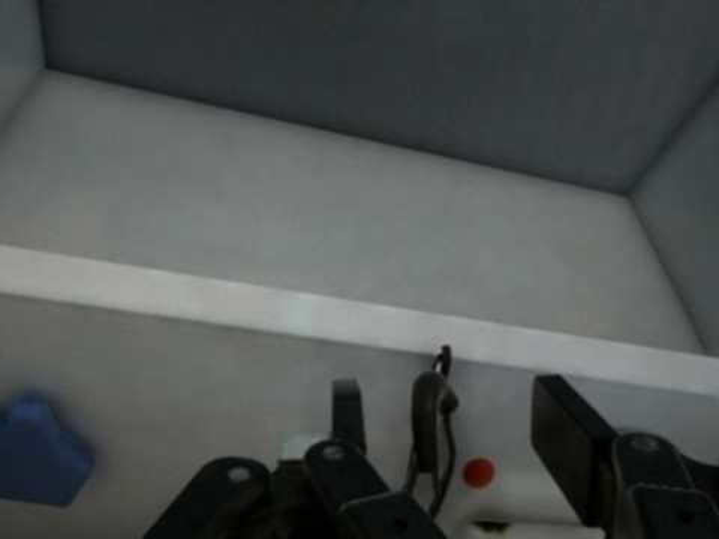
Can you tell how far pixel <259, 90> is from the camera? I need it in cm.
about 42.9 cm

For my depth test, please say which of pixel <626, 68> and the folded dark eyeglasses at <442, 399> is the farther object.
pixel <626, 68>

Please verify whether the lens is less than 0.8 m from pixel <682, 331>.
yes

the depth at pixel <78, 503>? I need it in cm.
about 25.9 cm

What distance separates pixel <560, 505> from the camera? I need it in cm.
about 27.0 cm

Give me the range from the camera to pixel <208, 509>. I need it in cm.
about 9.8 cm

